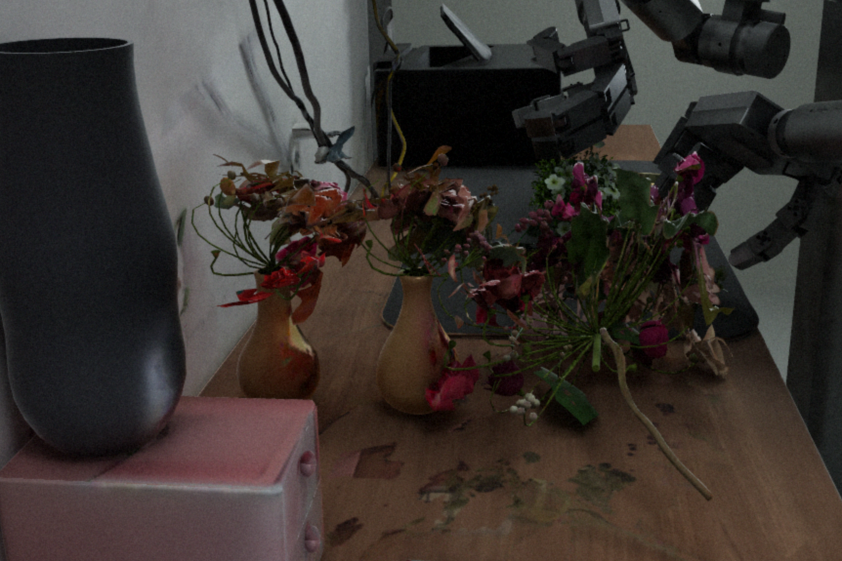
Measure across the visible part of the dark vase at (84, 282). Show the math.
Real size ~ 22.7 cm
Endpoints: (65, 38), (98, 456)
Size in the image = sqrt((98 - 65)**2 + (456 - 38)**2) = 419 px
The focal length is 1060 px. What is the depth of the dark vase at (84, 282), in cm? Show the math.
Depth = focal length * real size / size in the image = 1060 * 22.7 / 419 = 57.4 cm
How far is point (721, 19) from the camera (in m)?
1.472
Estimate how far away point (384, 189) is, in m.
1.546
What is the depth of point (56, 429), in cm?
56.5
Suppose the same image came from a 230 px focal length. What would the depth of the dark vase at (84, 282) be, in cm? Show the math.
Depth = focal length * real size / size in the image = 230 * 22.7 / 419 = 12.5 cm
